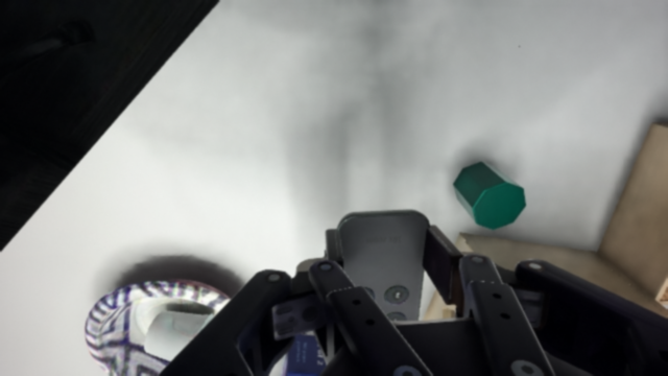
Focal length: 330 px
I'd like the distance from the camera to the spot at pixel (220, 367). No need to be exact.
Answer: Close to 3 inches.
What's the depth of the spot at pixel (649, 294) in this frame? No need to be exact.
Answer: I'd estimate 10 inches.
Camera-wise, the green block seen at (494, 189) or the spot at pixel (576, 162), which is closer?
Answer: The green block seen at (494, 189) is closest.
